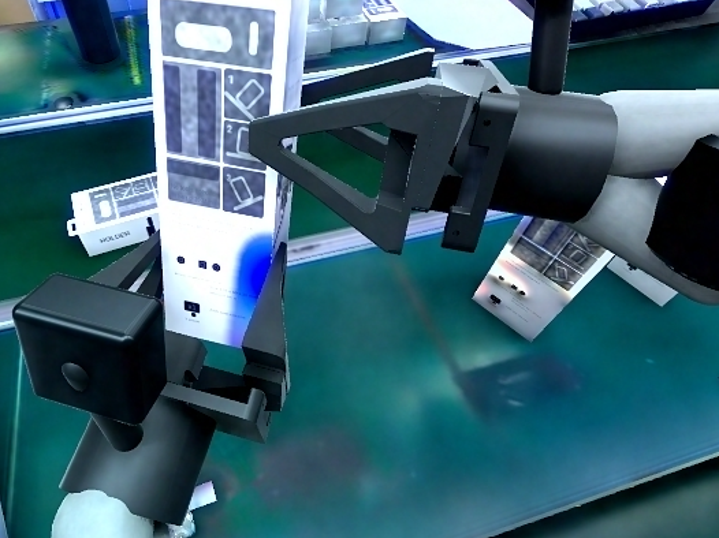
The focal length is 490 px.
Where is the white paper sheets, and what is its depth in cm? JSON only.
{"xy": [470, 3], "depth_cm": 91.8}
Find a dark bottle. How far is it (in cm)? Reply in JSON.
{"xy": [93, 12], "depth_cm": 71.8}
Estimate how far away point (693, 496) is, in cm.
103.5
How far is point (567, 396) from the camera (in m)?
0.451
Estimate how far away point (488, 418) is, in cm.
43.7
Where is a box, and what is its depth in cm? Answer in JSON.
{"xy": [380, 30], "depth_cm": 81.2}
